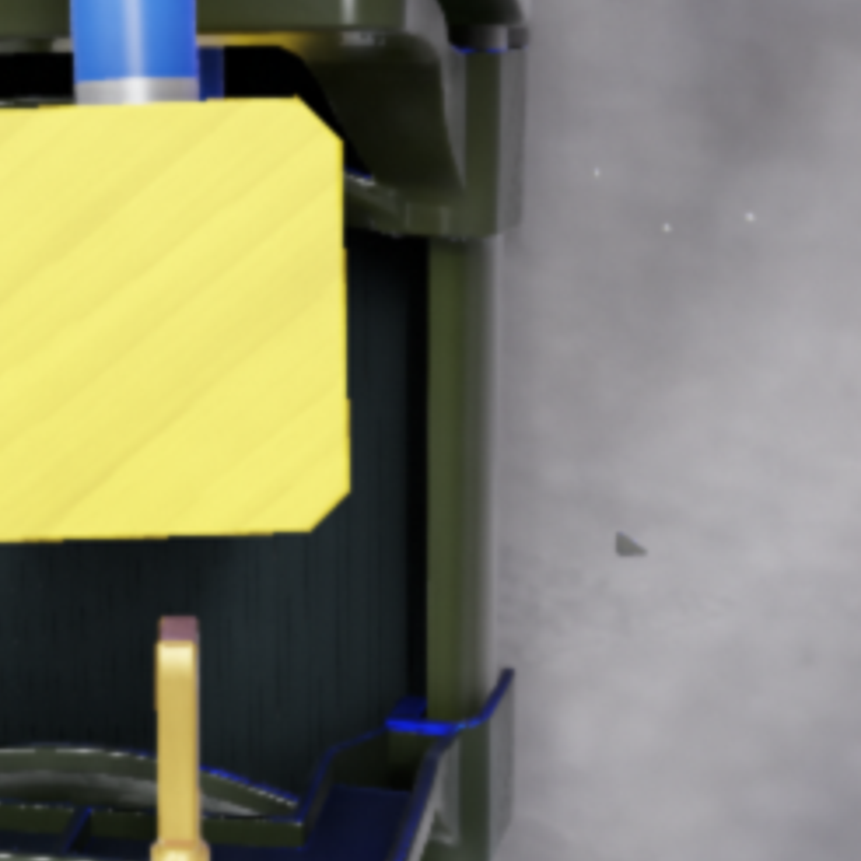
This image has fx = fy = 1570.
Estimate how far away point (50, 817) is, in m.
0.175
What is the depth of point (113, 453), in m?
0.096
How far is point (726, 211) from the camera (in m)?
0.203
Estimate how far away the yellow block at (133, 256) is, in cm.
9.5
